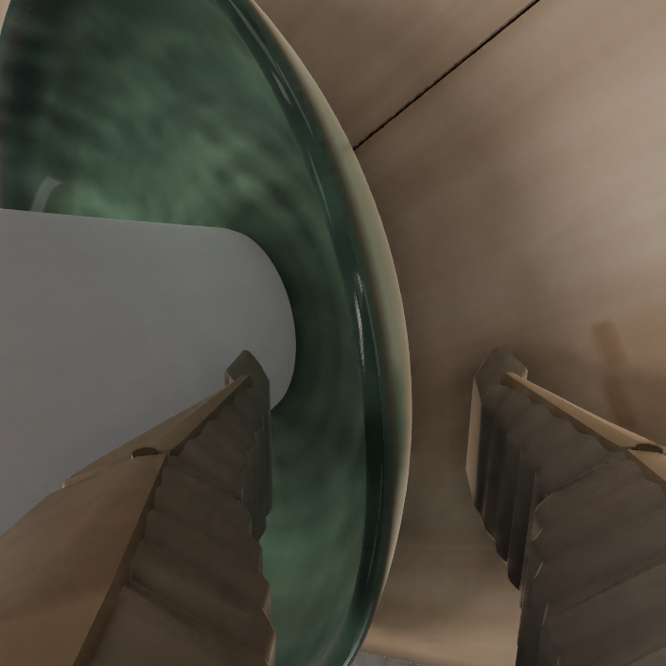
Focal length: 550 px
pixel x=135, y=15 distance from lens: 0.143 meters
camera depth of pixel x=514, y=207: 0.117 meters
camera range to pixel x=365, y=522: 0.090 meters
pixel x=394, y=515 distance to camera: 0.090 meters
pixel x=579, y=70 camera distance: 0.103 meters
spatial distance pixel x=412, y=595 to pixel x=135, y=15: 0.178 meters
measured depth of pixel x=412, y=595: 0.164 meters
